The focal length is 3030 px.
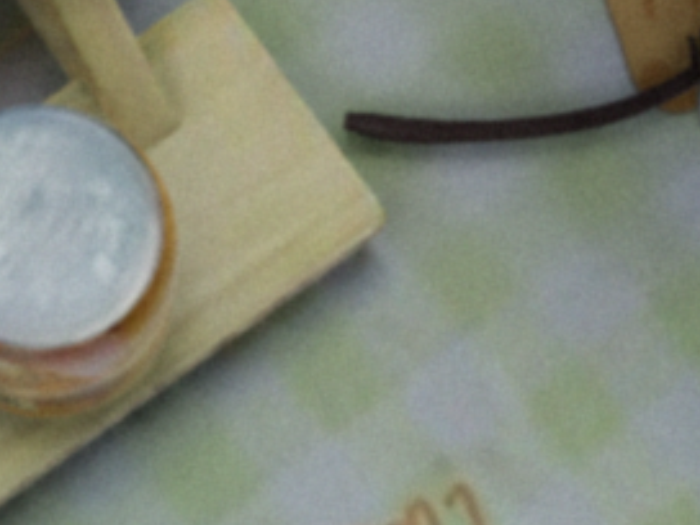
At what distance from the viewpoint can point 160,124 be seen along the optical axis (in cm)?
78.0

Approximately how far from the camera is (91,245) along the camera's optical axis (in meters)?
0.684

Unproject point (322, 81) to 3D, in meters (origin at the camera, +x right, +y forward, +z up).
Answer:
(-0.007, 0.836, 0.050)

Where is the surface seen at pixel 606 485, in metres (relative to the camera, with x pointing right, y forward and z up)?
(0.069, 0.821, -0.060)

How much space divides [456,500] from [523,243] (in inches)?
2.89

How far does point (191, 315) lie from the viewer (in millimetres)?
775

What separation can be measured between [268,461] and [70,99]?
11.3cm

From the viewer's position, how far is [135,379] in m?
0.763

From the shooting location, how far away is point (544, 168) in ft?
2.745

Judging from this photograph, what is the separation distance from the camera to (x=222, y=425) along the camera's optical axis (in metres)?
0.816

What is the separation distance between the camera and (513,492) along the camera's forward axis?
81.9 cm

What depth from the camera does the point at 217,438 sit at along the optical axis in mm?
815

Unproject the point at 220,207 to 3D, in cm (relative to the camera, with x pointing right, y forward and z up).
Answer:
(-3.4, 78.1, 1.4)

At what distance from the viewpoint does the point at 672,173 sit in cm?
83.9
